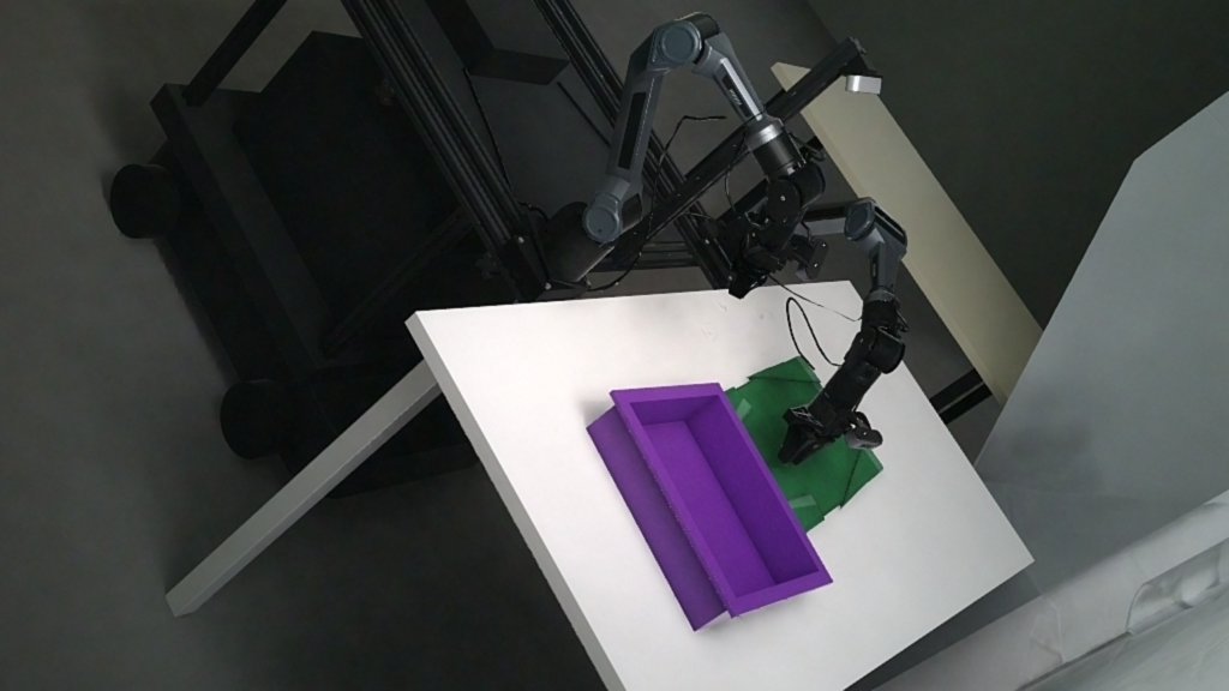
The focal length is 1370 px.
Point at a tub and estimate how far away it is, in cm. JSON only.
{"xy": [737, 518], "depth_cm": 206.1}
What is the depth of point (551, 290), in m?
2.035
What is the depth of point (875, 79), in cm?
208.2
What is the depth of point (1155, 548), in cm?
274.9
